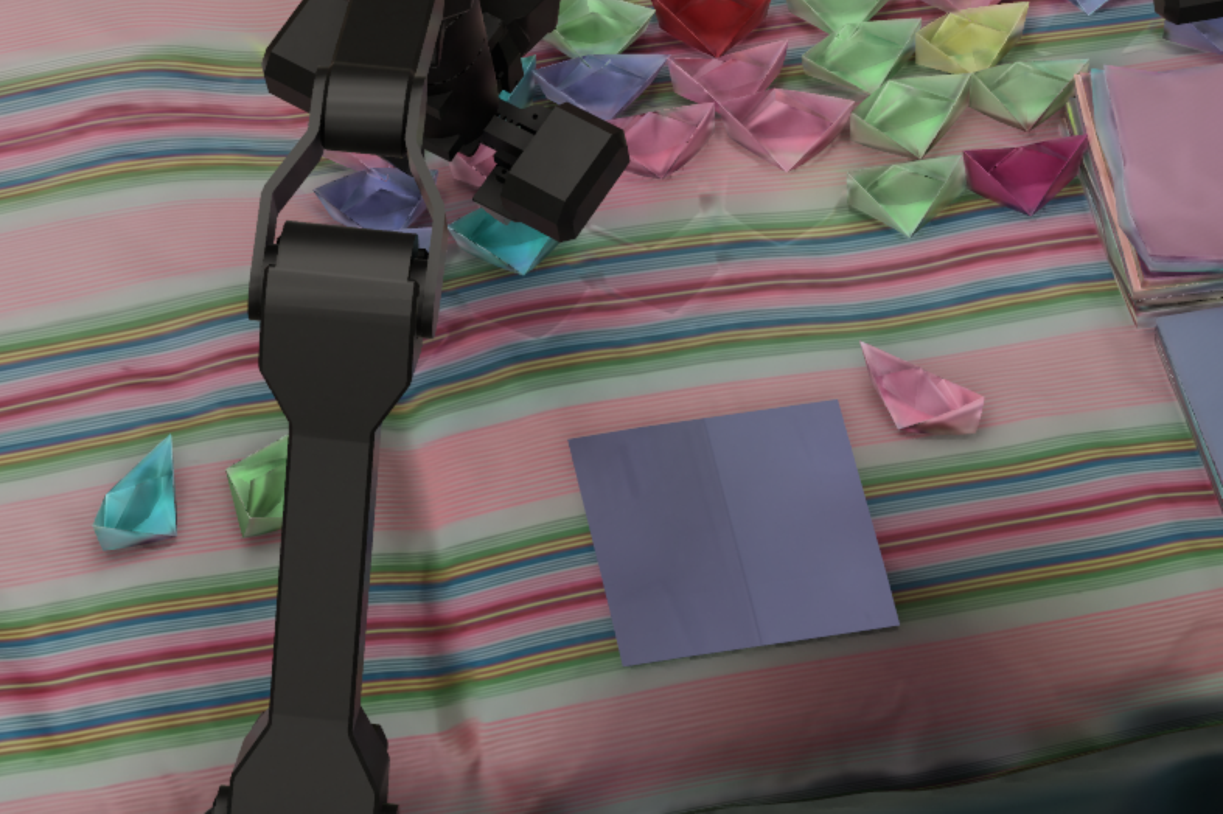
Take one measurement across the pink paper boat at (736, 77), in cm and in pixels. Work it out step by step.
True size ≈ 5.8 cm
Edges: (673, 88), (779, 71)
Size in pixels = √((779 - 673)² + (88 - 71)²) = 107 px
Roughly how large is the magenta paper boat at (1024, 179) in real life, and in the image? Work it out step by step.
True size ≈ 5.9 cm
Edges: (966, 187), (1078, 172)
Size in pixels = √((1078 - 966)² + (187 - 172)²) = 113 px
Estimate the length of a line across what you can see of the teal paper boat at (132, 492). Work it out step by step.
True size ≈ 3.6 cm
Edges: (104, 495), (175, 490)
Size in pixels = √((175 - 104)² + (495 - 490)²) = 71 px
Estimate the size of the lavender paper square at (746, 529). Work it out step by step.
True size ≈ 14.0 cm
Edges: (595, 552), (868, 511)
Size in pixels = √((868 - 595)² + (552 - 511)²) = 276 px
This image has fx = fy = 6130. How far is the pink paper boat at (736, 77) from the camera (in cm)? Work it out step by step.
Depth = focal length × true size / size in pixels = 6130 × 5.8 / 107 = 332.3 cm
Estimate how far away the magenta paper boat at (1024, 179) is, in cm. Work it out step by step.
Depth = focal length × true size / size in pixels = 6130 × 5.9 / 113 = 320.1 cm
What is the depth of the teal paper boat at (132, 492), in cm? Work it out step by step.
Depth = focal length × true size / size in pixels = 6130 × 3.6 / 71 = 310.8 cm
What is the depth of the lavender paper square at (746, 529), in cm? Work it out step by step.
Depth = focal length × true size / size in pixels = 6130 × 14.0 / 276 = 310.9 cm
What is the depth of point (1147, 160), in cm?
317.9
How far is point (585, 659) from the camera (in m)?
3.029
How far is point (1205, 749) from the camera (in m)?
3.098
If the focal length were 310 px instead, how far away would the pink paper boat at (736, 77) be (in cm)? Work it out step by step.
Depth = focal length × true size / size in pixels = 310 × 5.8 / 107 = 16.8 cm
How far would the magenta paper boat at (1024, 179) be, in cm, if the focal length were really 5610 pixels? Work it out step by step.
Depth = focal length × true size / size in pixels = 5610 × 5.9 / 113 = 292.9 cm
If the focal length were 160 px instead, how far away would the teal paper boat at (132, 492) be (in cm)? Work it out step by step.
Depth = focal length × true size / size in pixels = 160 × 3.6 / 71 = 8.1 cm
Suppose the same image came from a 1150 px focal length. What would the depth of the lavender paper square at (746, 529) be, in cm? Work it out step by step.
Depth = focal length × true size / size in pixels = 1150 × 14.0 / 276 = 58.3 cm
